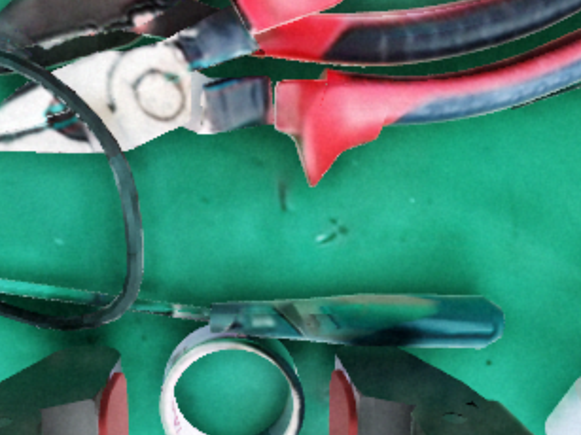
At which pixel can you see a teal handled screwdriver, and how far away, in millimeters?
(404, 316), 207 millimeters

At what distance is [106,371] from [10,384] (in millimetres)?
29

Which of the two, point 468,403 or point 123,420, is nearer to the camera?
point 468,403

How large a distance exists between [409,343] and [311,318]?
34 millimetres

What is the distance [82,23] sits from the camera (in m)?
0.194

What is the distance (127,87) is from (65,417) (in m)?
0.100

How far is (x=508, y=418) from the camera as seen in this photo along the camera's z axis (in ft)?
0.536

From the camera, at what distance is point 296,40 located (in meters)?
0.196

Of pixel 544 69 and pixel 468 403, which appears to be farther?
pixel 544 69

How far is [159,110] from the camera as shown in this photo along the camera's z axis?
0.190 metres

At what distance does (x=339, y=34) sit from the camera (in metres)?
0.196

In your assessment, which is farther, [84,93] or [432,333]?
[432,333]

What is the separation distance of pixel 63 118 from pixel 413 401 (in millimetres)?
134

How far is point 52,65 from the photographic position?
0.196 metres

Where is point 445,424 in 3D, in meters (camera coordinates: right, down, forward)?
(0.039, 0.053, 0.159)

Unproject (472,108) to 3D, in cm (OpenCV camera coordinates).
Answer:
(5.6, -3.4, 20.1)

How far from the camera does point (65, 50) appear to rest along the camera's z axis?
7.69 inches

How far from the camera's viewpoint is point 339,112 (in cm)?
19.5
